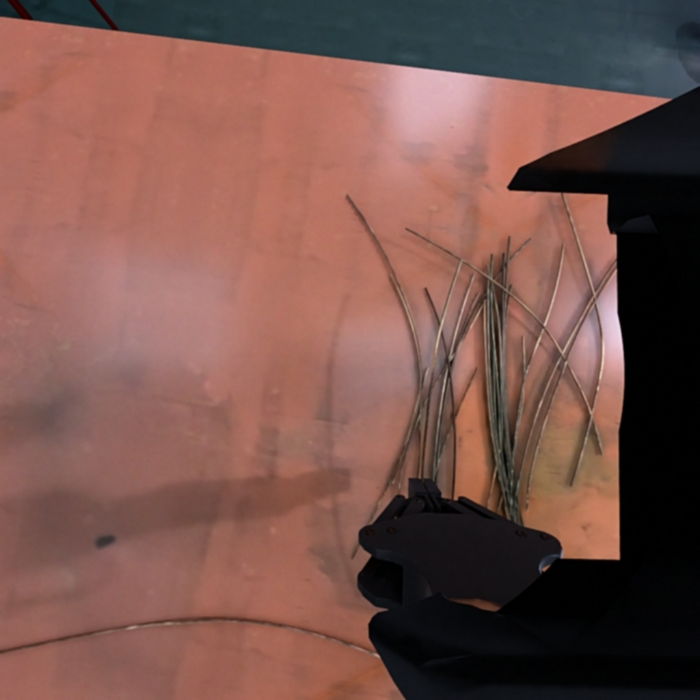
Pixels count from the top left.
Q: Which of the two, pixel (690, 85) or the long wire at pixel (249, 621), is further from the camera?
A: pixel (690, 85)
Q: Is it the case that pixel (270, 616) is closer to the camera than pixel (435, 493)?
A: No.
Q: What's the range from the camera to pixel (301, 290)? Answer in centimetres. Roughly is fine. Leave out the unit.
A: 23
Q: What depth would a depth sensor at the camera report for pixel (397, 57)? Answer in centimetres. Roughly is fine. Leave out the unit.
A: 103
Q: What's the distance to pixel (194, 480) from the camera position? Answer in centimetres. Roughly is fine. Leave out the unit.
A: 22
